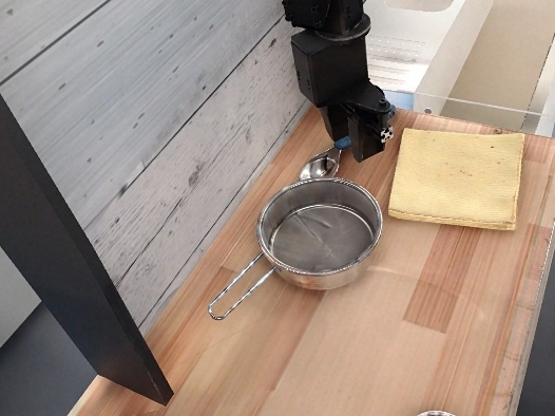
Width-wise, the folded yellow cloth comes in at 4 inches.
